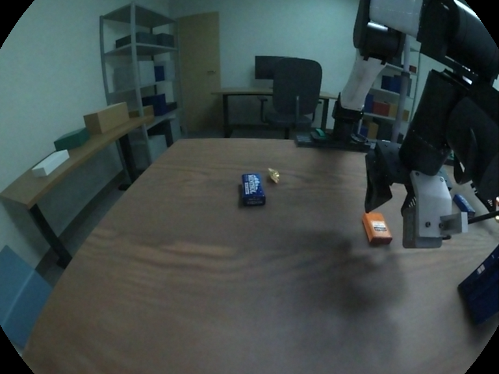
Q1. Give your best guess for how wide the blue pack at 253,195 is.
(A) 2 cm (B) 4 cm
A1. B

